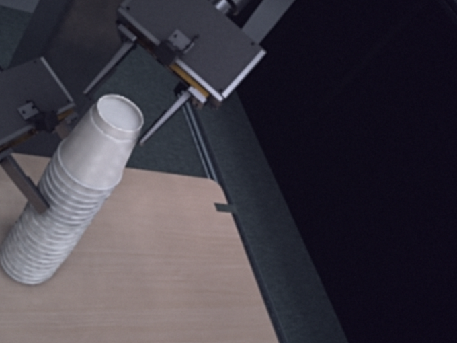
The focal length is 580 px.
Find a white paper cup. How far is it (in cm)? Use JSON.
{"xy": [89, 150], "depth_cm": 67.0}
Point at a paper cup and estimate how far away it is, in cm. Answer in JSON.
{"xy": [54, 177], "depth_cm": 71.3}
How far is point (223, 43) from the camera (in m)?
0.678
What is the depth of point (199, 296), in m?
0.995
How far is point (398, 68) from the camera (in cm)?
206.5
